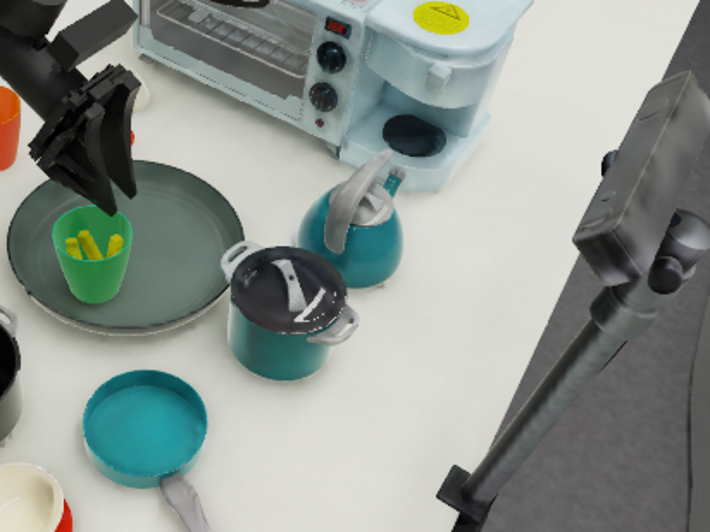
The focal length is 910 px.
Measured from the camera, the green cup at x=104, y=274 is 0.86 m away.
Measured from the camera, point x=112, y=37 is 0.79 m away.
Measured from the camera, the teal frying pan at x=152, y=410 is 0.84 m away.
Measured from the camera, the light blue toaster oven at x=436, y=24 is 0.99 m away.
Measured from the camera, the teal kettle at x=317, y=229 is 0.97 m away.
Measured from the camera, point x=335, y=188 is 0.98 m away.
Of point x=409, y=216 and point x=92, y=83, the one with the larger depth is point x=409, y=216.
Weighing point x=116, y=145 against point x=43, y=494 for camera distance, the nearer is point x=43, y=494.
